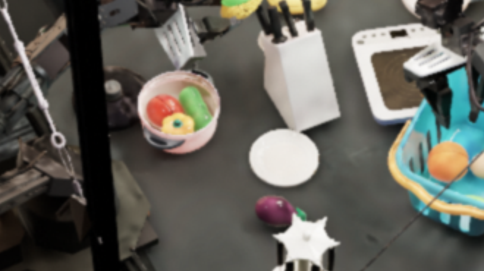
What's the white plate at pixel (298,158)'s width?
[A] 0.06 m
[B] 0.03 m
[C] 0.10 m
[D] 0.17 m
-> C
